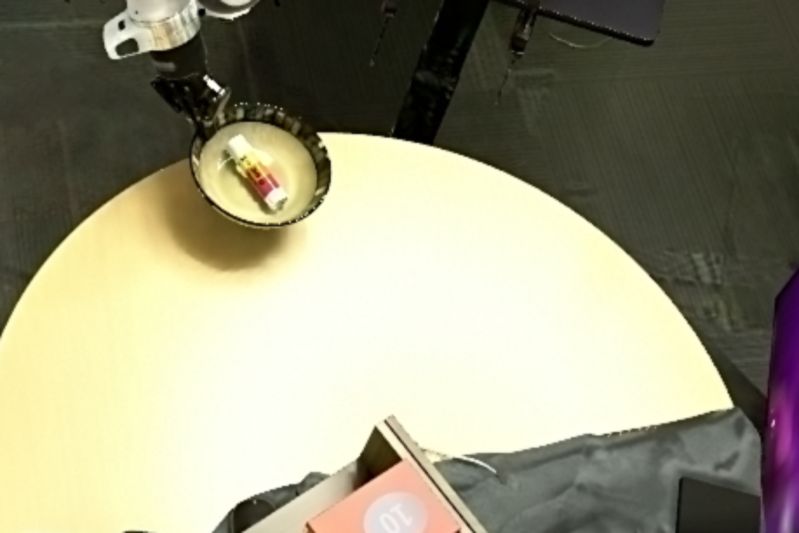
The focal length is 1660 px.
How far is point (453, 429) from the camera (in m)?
2.210
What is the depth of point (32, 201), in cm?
317.9
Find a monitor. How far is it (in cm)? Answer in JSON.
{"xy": [798, 516], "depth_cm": 218.6}
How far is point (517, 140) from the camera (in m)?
3.389
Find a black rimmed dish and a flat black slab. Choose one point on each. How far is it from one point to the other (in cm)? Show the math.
Black rimmed dish: at (279, 147), depth ≈ 234.7 cm
Flat black slab: at (705, 511), depth ≈ 217.4 cm
Difference in the image plane ≈ 73.4 cm
Depth difference = 234.7 − 217.4 = 17.3 cm
Distance = √(difference in the image plane² + depth difference²) = √(73.4² + 17.3²) = 75.4 cm
